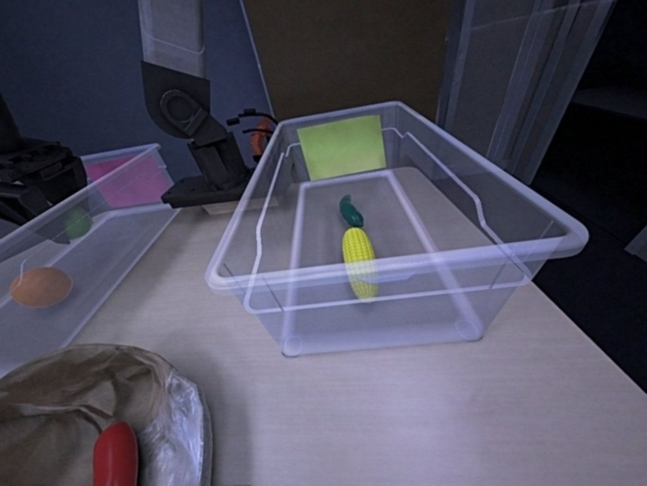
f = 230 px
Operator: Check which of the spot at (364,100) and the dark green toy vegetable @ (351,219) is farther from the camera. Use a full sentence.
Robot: Between the spot at (364,100) and the dark green toy vegetable @ (351,219), the object deeper in the scene is the spot at (364,100).
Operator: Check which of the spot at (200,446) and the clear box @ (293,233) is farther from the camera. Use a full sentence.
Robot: Between the spot at (200,446) and the clear box @ (293,233), the object deeper in the scene is the clear box @ (293,233).
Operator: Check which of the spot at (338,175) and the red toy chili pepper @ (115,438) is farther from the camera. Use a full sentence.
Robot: Between the spot at (338,175) and the red toy chili pepper @ (115,438), the object deeper in the scene is the spot at (338,175).
